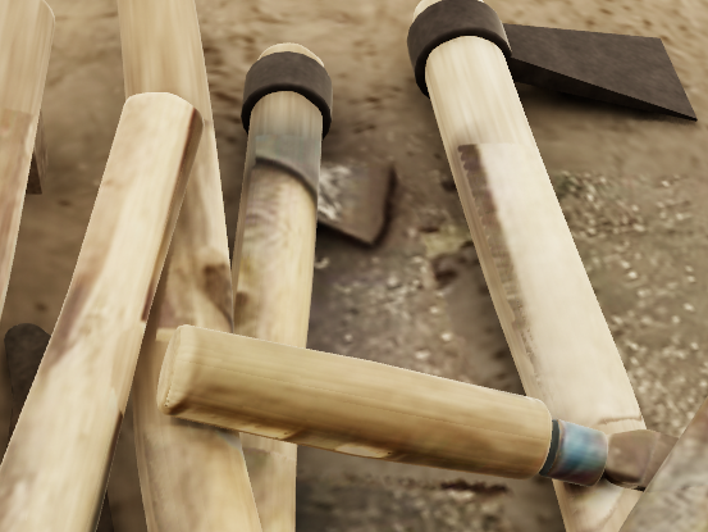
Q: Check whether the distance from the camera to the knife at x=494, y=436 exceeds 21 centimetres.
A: yes
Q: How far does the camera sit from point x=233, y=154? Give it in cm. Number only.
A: 74.2
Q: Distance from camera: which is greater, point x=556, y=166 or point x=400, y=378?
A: point x=556, y=166
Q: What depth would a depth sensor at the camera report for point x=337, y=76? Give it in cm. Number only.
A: 78.9
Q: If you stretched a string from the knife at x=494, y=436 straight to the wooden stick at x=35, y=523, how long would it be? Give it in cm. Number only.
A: 16.3
